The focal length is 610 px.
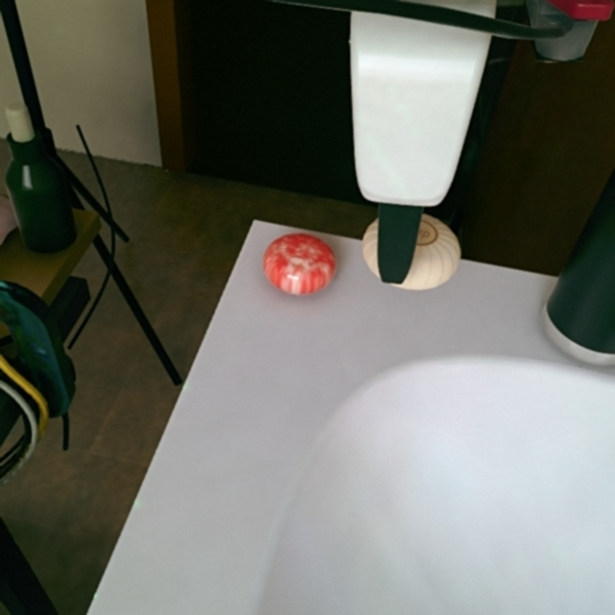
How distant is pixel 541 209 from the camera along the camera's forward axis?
112.6 centimetres

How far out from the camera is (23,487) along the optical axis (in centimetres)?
123.8

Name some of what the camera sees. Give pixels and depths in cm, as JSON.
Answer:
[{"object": "red round soap", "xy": [307, 274], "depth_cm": 42.0}, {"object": "dark green bottle", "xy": [37, 221], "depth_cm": 48.8}]

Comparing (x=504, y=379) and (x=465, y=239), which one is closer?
(x=504, y=379)

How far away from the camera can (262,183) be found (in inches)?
80.19

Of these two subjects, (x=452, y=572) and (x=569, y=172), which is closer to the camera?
(x=452, y=572)

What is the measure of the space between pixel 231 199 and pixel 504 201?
89.3 centimetres

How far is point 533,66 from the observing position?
1.384 metres

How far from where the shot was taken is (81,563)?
114.5 centimetres

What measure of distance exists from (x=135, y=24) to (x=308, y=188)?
70.5 cm

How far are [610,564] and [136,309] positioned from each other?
43.83 inches

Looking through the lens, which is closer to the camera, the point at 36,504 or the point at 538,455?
the point at 538,455

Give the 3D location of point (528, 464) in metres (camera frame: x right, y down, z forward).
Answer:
(0.152, 0.108, 0.423)

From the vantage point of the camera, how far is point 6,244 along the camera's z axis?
1.697 ft

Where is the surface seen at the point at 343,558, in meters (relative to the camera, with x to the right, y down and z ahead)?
(0.021, 0.145, 0.355)

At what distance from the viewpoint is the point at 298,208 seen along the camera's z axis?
196.7 centimetres

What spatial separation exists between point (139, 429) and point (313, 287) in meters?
1.041

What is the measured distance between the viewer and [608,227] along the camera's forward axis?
354 mm
